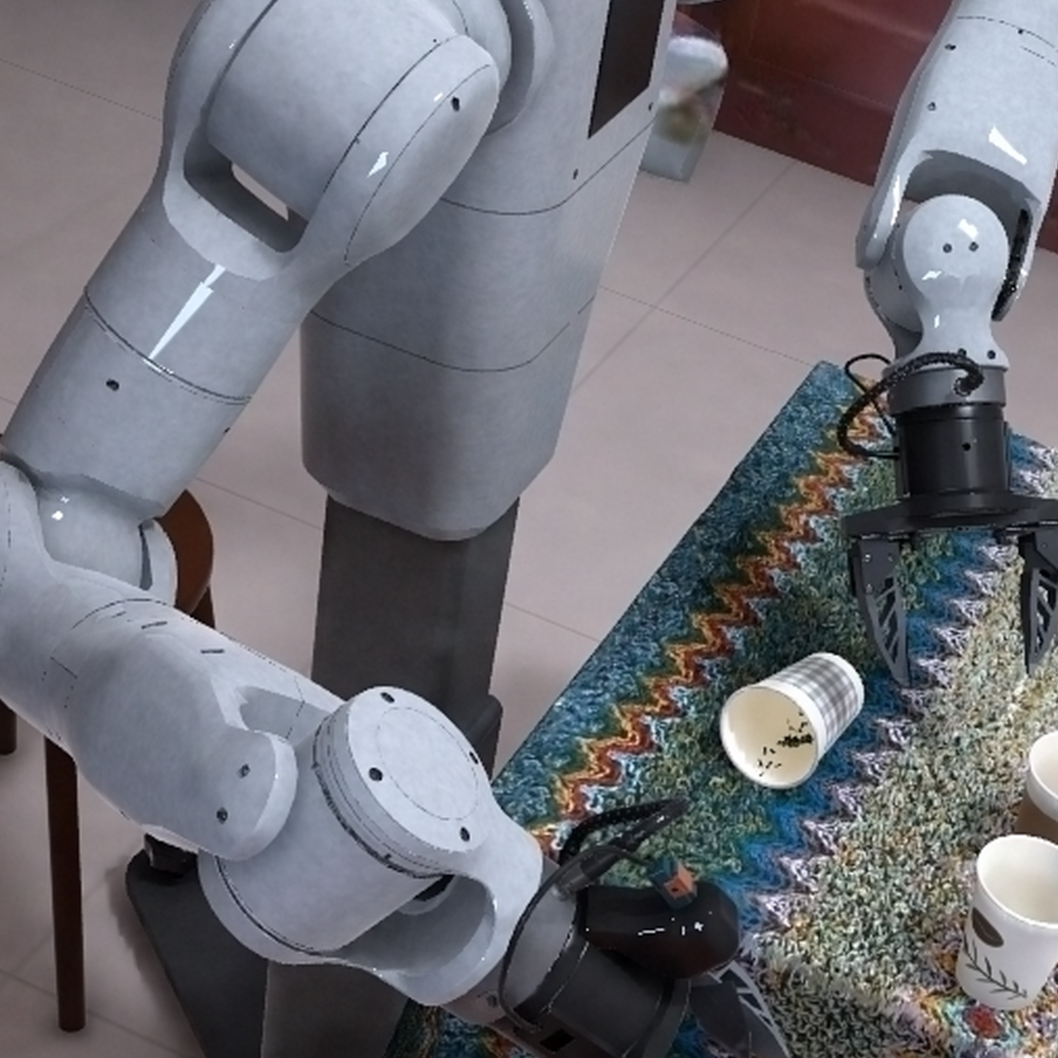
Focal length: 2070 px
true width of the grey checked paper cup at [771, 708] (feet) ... 0.2
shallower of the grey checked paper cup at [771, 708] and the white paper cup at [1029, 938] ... white paper cup
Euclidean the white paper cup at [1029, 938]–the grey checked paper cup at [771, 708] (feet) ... 0.9
